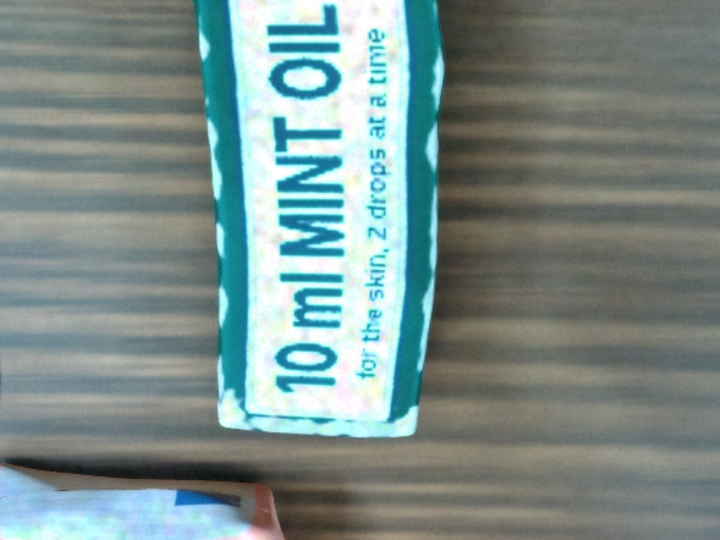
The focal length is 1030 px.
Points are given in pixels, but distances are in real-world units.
The segment joining the spot at (93, 539) and the spot at (17, 445) has a length of 3 cm.
Given the spot at (93, 539) and the spot at (348, 10), the farther one from the lens is the spot at (93, 539).
Measured from the camera, the spot at (698, 258) is 17 cm away.
The spot at (444, 351) is at a depth of 18 cm.
The straight-line distance between the spot at (348, 10) and the spot at (602, 342) is 8 cm.
The depth at the spot at (362, 280) is 15 cm.
